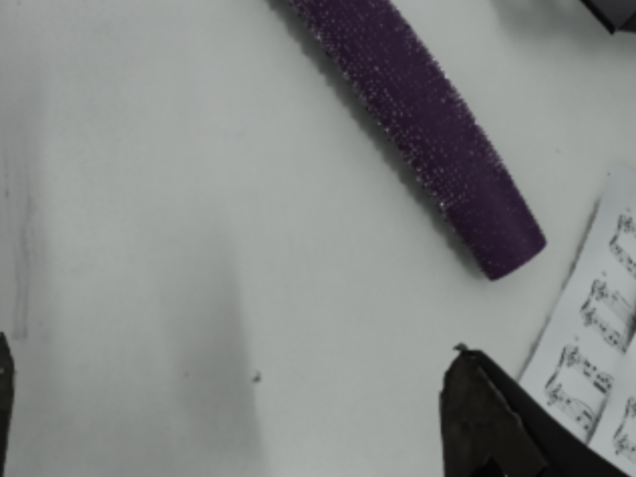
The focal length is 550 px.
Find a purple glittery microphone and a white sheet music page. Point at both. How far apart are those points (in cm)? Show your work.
Purple glittery microphone: at (345, 11), depth ≈ 23.5 cm
White sheet music page: at (612, 264), depth ≈ 23.7 cm
Offset across the image ≈ 18.7 cm
Depth offset = 23.7 − 23.5 = 0.2 cm
Straight-line distance = √(offset across the image² + depth offset²) = √(18.7² + 0.2²) = 18.7 cm
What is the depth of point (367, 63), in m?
0.23
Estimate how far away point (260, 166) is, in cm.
23.5
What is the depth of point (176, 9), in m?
0.27
